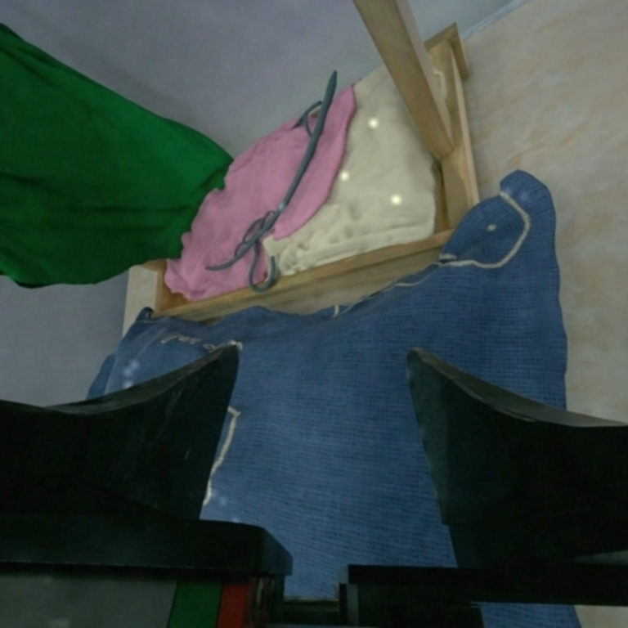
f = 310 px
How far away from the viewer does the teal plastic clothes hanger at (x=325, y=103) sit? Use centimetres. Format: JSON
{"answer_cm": 37.1}
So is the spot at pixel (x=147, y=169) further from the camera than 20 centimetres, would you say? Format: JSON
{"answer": true}
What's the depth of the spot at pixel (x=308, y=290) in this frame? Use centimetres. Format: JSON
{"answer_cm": 42.6}
